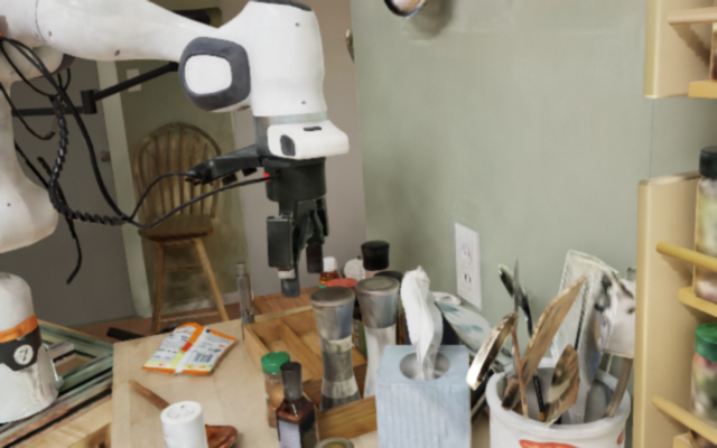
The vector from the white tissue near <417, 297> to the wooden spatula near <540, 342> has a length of 10.2in.
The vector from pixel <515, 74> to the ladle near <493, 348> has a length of 14.7in.
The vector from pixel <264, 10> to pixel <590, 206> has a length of 16.2in.
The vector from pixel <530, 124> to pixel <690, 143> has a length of 9.5in.
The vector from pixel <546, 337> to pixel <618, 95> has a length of 9.5in.
